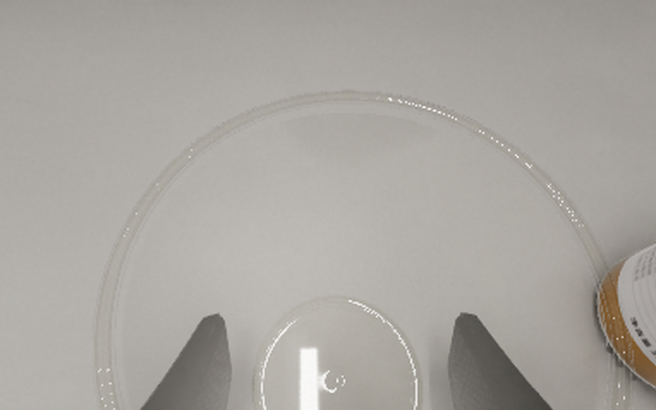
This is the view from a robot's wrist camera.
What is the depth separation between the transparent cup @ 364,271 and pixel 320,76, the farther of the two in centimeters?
Around 8.1 cm
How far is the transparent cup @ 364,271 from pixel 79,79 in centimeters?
Around 17.4 cm
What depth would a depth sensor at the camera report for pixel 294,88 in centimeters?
Around 21.4 cm
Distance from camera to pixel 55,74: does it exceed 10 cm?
Yes
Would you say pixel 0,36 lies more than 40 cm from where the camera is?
No
